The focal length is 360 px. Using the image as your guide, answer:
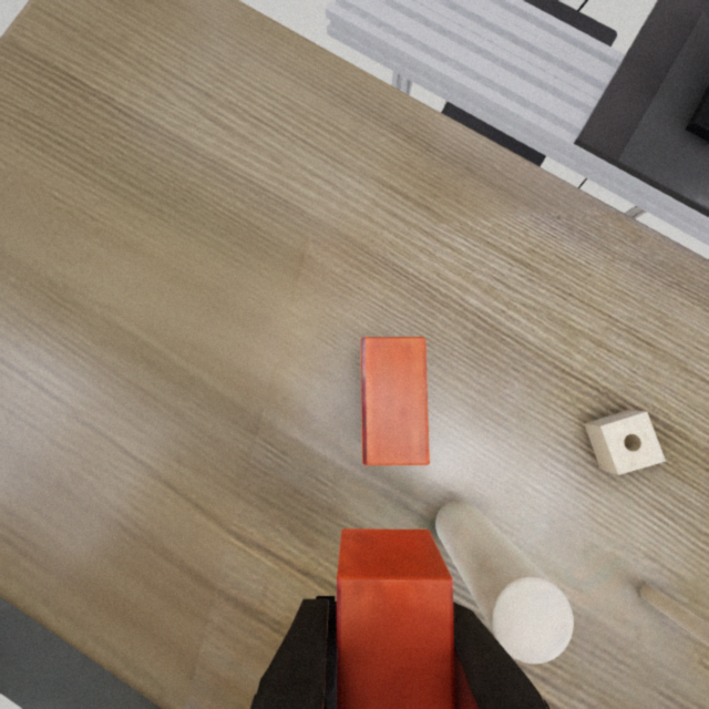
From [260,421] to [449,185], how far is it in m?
0.20

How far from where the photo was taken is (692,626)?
17.9cm

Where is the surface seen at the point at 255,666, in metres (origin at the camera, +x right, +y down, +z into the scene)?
(-0.058, 0.181, 0.209)

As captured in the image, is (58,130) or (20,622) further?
(58,130)

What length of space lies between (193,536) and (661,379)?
0.30 meters

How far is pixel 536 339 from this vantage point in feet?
0.74

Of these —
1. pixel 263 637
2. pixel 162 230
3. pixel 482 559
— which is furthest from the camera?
pixel 162 230

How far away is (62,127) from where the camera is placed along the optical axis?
0.24 m

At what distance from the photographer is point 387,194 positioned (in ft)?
0.77

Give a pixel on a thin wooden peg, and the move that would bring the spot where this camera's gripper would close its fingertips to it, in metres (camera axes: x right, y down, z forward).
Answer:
(695, 622), offset (0.160, 0.047, 0.069)

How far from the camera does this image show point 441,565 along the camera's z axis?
0.317ft

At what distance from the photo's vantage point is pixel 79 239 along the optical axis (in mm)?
233

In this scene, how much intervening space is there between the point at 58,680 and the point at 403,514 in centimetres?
22.5

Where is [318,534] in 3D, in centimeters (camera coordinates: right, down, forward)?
(-2.2, 10.8, 21.6)

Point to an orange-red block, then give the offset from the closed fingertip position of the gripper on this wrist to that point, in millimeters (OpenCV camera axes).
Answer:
[407, 396], offset (14, -68, 56)

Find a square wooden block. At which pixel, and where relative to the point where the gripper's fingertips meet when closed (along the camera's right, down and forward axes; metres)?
[619,444], offset (0.141, -0.035, 0.096)

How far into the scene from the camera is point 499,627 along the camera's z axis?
0.13 m

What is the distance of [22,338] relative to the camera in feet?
0.75

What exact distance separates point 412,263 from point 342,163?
0.268ft
